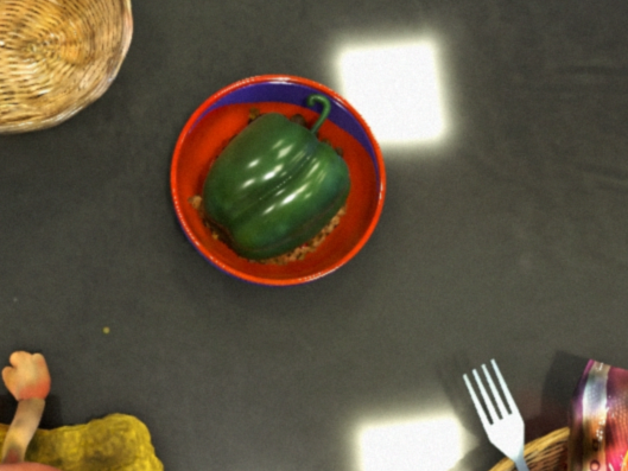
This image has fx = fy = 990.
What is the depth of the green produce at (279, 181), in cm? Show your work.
True size ≈ 9.2 cm
Edge pixels: (203, 215), (339, 156)
Size in the image = sqrt((339 - 203)^2 + (215 - 156)^2) = 148 px
Distance = focal length * true size / size in the image = 990 * 9.2 / 148 = 61.5 cm
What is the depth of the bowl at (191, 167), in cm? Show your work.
True size ≈ 14.0 cm
Edge pixels: (170, 180), (385, 180)
Size in the image = 385 - 170 = 215 px
Distance = focal length * true size / size in the image = 990 * 14.0 / 215 = 64.5 cm
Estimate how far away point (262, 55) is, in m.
0.697
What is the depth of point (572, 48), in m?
0.708
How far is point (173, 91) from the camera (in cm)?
69.1
